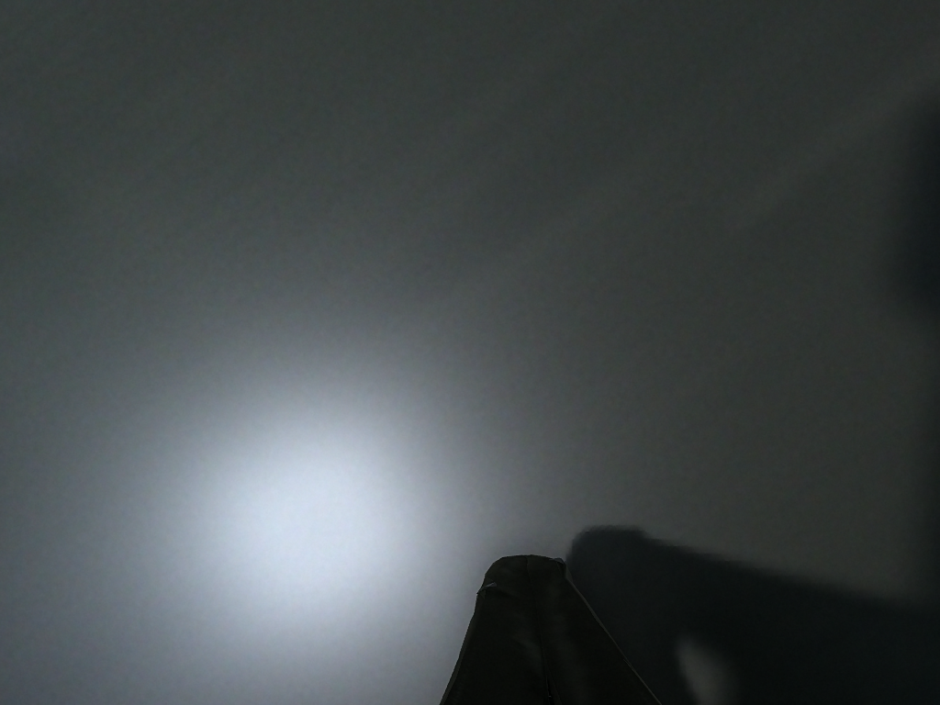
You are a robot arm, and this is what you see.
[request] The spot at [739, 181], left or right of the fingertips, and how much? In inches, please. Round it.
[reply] About 1 in to the right, I think.
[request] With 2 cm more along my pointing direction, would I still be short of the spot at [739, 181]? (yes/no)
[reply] Yes
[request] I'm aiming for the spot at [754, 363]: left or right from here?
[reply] The answer is right.
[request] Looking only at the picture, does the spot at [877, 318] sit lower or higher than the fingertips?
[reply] The spot at [877, 318] is higher in the picture.
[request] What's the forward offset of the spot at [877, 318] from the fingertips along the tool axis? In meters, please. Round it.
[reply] Roughly 0.03 m ahead of the tips.
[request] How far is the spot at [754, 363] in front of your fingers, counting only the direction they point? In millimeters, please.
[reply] Around 26 mm to go.
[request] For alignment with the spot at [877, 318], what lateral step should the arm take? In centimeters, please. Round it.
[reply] About 5 cm to the right, I think.
